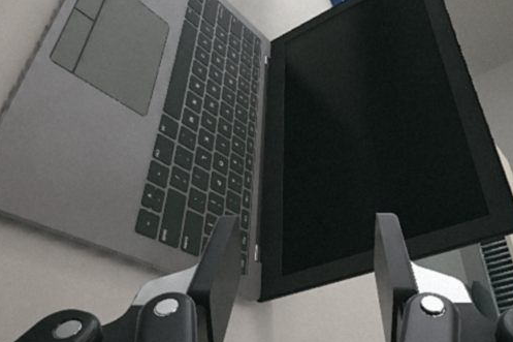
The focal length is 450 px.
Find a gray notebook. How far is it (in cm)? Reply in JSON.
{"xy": [275, 129], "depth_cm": 45.4}
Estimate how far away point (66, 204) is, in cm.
25.5
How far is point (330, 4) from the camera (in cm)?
83.4
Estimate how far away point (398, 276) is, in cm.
11.0
